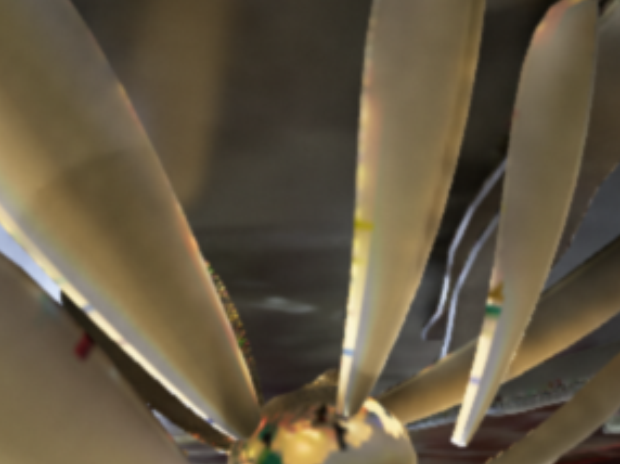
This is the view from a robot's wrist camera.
Input: How far does point (399,46) lie from the point of view of this shot? Reply in plain English.
Output: That's 6.0 cm.
Input: Depth of point (610,111) from the viewer? Reply in plain English.
Output: That's 7.5 cm.
Input: How much is the distance from point (399,46) to point (100,100)? Reply in plain English.
Output: Somewhere around 1.3 cm.
Input: How far from the camera would you say point (417,313) is? Reply in plain English.
Output: Roughly 12.1 cm from the viewpoint.
Input: Depth of point (100,100) from the viewer? Reply in plain English.
Output: I'd say 6.1 cm.
